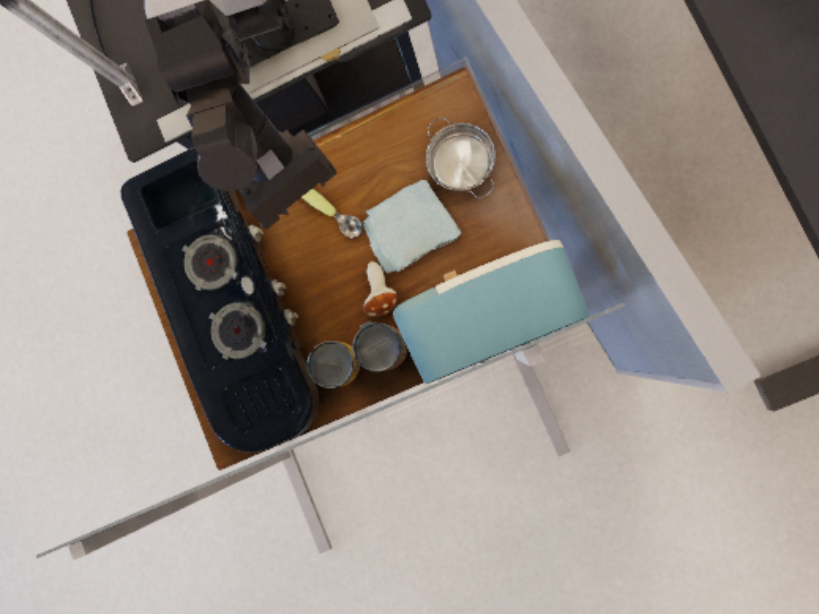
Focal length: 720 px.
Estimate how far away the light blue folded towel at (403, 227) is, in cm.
107.1
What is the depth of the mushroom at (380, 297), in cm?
108.8
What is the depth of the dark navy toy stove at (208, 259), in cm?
107.5
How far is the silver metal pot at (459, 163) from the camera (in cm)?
101.6
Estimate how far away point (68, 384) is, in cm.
188.3
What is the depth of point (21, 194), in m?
1.945
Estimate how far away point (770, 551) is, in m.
1.578
